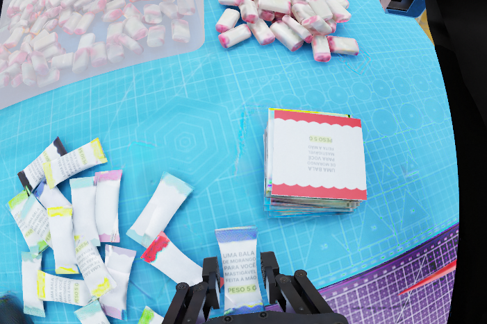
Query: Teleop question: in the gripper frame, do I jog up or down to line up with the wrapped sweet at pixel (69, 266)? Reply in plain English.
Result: In the tool frame, pointing straight at the wrapped sweet at pixel (69, 266) requires the gripper to move down.
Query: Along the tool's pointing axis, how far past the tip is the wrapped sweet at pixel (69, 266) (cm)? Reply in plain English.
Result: The gripper's remaining advance to be level with the wrapped sweet at pixel (69, 266) is 1.7 centimetres.
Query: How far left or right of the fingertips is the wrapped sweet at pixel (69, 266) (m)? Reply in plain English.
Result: For the fingers to line up with the wrapped sweet at pixel (69, 266), the hand should shift 0.139 metres left.
